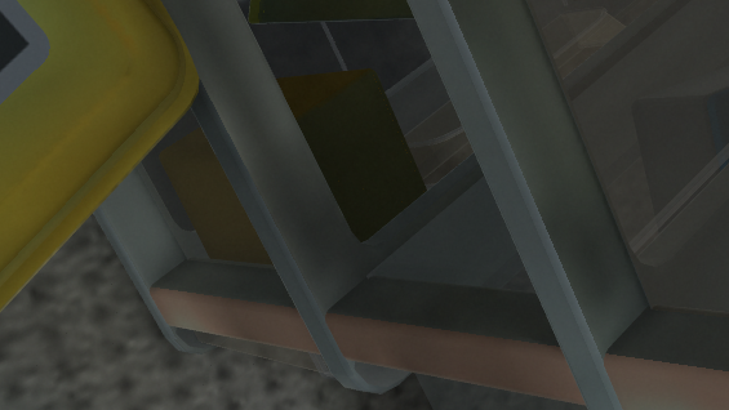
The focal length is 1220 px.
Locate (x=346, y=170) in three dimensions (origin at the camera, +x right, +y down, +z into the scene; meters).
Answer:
(-0.004, -0.007, 0.243)

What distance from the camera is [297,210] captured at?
8.07 inches

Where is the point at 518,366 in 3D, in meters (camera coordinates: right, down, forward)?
(0.022, 0.023, 0.176)

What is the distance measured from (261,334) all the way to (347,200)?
32mm

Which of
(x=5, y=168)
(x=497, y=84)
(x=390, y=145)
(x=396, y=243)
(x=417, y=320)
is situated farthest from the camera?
(x=390, y=145)

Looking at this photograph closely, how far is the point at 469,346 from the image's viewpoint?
18.2 cm

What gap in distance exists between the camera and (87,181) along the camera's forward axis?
177 millimetres

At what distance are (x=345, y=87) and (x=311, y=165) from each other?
0.132 feet

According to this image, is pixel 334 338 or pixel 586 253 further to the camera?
pixel 334 338

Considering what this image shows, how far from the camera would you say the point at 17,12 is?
16.9cm

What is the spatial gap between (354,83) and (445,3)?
0.334ft

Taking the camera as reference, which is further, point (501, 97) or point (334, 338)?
point (334, 338)

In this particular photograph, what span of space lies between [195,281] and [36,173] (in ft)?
0.264

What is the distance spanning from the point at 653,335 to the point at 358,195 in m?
0.096

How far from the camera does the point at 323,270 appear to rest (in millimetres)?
209

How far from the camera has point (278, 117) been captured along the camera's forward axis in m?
0.202

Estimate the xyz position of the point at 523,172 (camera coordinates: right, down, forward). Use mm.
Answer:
(20, -4, 151)

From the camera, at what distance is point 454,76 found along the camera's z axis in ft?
0.487

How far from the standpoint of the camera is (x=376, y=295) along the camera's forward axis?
8.11 inches

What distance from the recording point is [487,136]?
0.494 ft

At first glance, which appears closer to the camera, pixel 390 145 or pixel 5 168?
pixel 5 168

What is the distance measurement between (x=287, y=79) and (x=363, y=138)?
31mm

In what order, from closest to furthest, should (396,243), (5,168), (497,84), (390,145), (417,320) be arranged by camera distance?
(497,84)
(5,168)
(417,320)
(396,243)
(390,145)
